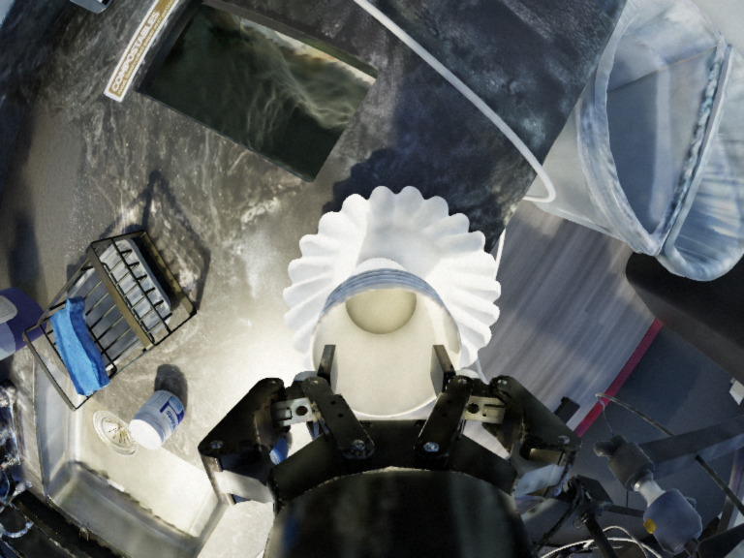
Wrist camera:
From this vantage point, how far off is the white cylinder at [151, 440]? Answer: 32.0cm.
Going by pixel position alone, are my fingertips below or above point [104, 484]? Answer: Above.
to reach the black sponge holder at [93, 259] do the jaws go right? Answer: Nope.
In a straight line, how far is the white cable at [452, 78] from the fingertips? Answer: 23.6cm.
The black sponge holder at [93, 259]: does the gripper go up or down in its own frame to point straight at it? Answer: Up.
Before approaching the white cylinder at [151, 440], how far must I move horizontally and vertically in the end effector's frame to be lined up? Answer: Left 25.6cm, down 15.9cm.
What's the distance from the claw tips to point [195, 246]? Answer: 23.9cm.
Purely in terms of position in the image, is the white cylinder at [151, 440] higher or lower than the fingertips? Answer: Lower.
